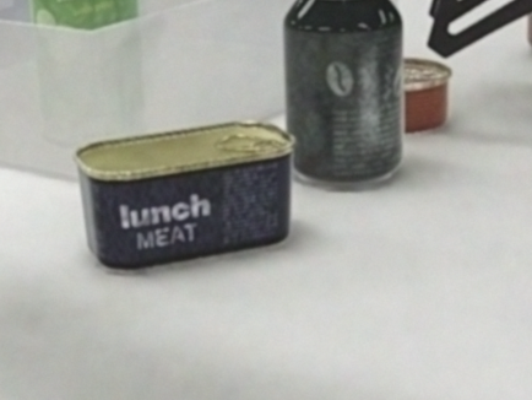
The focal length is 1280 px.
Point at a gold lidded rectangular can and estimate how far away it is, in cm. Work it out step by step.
Pixel: (153, 176)
Endpoints: (82, 211), (292, 181)
Span in pixels = √((292 − 82)² + (211 − 181)²) = 212 px
True span ≈ 9.9 cm
Depth = focal length × true span ÷ span in pixels = 1280 × 9.9 ÷ 212 = 59.8 cm
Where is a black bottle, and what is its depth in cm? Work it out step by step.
Pixel: (359, 84)
Endpoints: (283, 74), (402, 74)
Span in pixels = 402 − 283 = 119 px
True span ≈ 6.4 cm
Depth = focal length × true span ÷ span in pixels = 1280 × 6.4 ÷ 119 = 68.8 cm
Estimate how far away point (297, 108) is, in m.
0.685
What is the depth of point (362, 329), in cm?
52.1
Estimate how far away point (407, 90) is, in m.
0.770
